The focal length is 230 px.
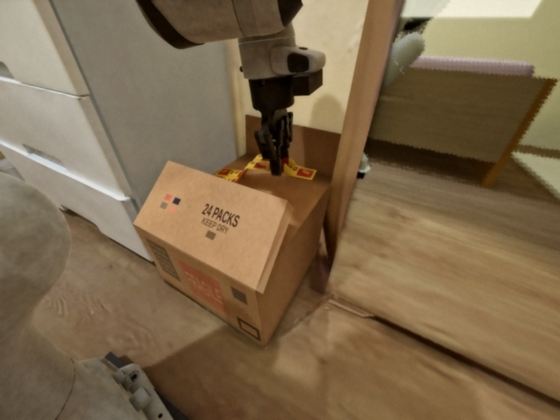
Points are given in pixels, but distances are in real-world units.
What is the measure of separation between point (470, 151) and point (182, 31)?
0.363 m

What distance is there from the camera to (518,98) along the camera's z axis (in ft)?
0.775

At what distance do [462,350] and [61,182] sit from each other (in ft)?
3.070

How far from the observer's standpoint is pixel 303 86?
0.331 metres

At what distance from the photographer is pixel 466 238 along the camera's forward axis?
1.064 feet

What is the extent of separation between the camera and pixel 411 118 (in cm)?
28.9

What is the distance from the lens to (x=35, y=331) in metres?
0.214

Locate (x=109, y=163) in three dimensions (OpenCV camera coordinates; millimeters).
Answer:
(-301, -81, 404)

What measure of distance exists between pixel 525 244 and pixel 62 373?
56.1cm

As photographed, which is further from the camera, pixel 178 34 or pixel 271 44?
pixel 271 44

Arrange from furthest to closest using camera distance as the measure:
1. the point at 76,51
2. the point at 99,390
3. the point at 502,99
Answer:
the point at 76,51 > the point at 99,390 > the point at 502,99

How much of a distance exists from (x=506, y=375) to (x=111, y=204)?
0.807 m

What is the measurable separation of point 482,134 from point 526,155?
4.9 centimetres

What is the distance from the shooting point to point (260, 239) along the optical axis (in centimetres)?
35.5

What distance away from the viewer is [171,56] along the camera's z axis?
0.448 metres

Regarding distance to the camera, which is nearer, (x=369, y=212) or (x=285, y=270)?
(x=369, y=212)

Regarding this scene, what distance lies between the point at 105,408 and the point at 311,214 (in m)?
0.419

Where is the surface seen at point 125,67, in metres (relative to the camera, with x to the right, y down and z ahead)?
(-0.258, -0.238, 0.384)

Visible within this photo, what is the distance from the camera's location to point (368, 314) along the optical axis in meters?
0.490

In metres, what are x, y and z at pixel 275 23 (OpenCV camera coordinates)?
(-0.005, -0.206, 0.253)

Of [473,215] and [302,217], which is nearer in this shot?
[473,215]

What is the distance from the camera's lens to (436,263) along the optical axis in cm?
36.4

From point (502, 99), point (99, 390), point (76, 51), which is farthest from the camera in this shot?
point (76, 51)
